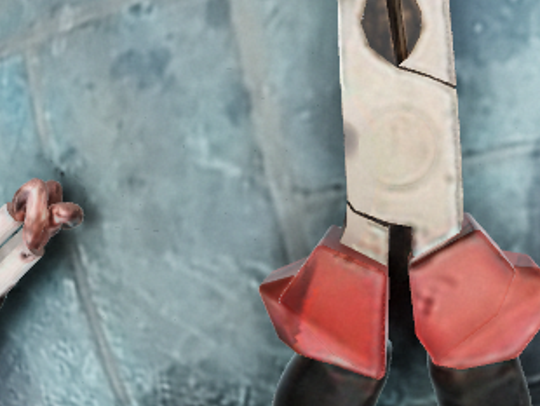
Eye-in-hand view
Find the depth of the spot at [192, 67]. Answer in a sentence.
The estimated depth of the spot at [192, 67] from the camera is 3.9 inches.
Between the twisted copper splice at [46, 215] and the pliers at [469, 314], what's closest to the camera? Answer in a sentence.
Of the twisted copper splice at [46, 215] and the pliers at [469, 314], the lower depth value goes to the pliers.
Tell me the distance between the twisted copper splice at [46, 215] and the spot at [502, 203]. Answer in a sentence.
The distance separating the twisted copper splice at [46, 215] and the spot at [502, 203] is roughly 3.2 inches.
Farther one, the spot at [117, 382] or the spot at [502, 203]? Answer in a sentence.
Comparing how far the spot at [117, 382] and the spot at [502, 203] are from the camera, the farther is the spot at [117, 382].
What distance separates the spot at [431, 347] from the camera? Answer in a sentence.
The range from the camera to the spot at [431, 347] is 3.1 inches.
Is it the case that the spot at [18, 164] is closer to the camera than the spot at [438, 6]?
No.
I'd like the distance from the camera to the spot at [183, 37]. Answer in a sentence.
The camera is separated from the spot at [183, 37] by 3.9 inches.
